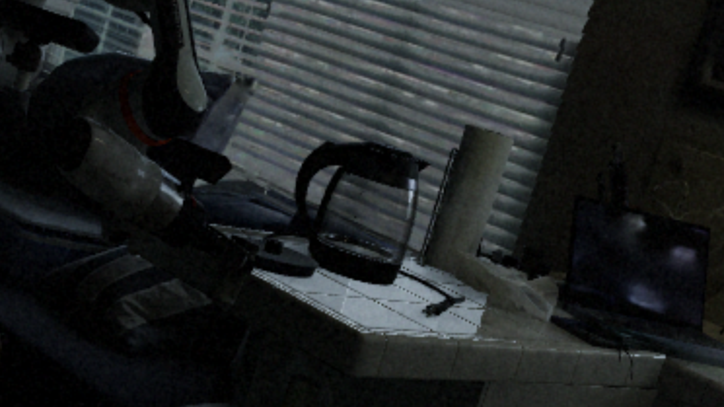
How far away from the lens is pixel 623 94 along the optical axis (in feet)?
10.959

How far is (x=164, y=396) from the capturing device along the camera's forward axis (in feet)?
10.198

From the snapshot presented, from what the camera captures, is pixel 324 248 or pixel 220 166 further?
pixel 324 248

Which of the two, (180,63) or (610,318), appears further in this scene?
(610,318)

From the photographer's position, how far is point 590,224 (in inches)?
105.95

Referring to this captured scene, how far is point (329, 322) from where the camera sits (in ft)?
6.461

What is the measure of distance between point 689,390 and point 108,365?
139.8 cm

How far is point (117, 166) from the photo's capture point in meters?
1.840

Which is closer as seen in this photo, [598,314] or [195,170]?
[195,170]

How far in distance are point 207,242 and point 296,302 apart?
0.159m

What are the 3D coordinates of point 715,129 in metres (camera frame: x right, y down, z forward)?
(0.807, -0.170, 3.142)

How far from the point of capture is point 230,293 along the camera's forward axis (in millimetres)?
2049

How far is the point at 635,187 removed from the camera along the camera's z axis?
10.765ft

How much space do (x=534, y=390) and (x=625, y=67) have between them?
133.4 cm

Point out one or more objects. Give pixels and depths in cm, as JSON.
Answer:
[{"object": "black laptop", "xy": [610, 295], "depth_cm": 268.1}, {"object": "white paper towel roll", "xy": [464, 222], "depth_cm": 265.6}, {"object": "glass kettle", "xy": [361, 199], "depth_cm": 231.2}]

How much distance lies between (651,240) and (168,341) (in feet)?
4.005

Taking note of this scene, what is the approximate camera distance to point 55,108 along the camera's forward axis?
12.618 ft

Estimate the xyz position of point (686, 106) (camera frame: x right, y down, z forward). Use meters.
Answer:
(0.754, -0.228, 3.207)
